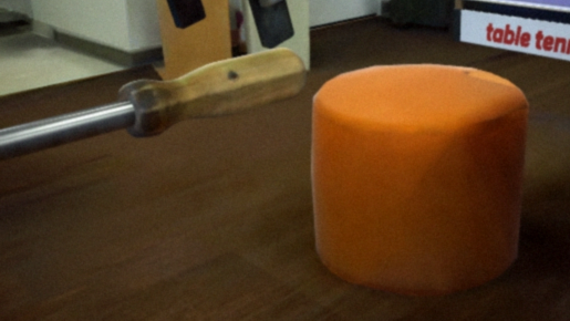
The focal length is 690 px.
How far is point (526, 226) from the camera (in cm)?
194.6
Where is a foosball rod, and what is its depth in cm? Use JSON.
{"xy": [257, 73], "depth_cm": 43.5}
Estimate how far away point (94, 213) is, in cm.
206.9
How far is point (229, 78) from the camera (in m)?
0.422
